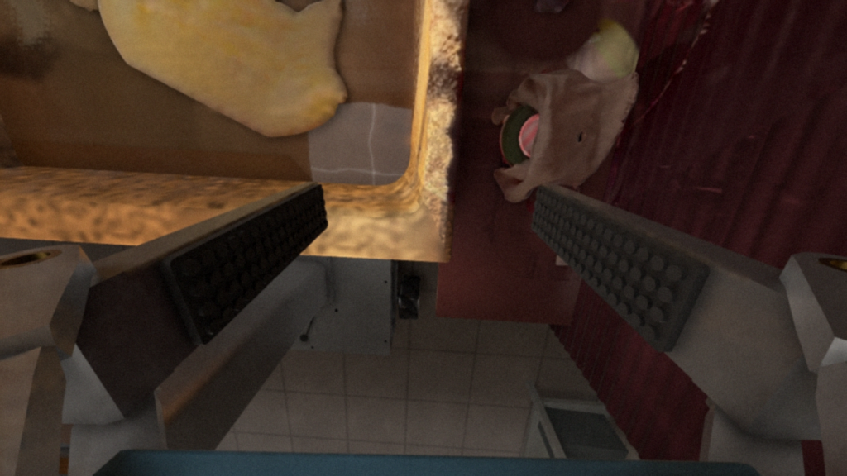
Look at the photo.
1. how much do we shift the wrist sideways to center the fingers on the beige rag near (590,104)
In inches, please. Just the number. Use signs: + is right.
7.3
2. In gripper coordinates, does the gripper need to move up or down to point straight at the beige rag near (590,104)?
up
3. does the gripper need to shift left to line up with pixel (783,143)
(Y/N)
N
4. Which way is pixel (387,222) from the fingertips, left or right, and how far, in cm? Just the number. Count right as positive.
-3.8
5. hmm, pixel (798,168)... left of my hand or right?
right
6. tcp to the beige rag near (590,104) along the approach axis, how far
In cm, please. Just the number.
21.1
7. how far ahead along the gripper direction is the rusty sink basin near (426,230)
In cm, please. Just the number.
9.8
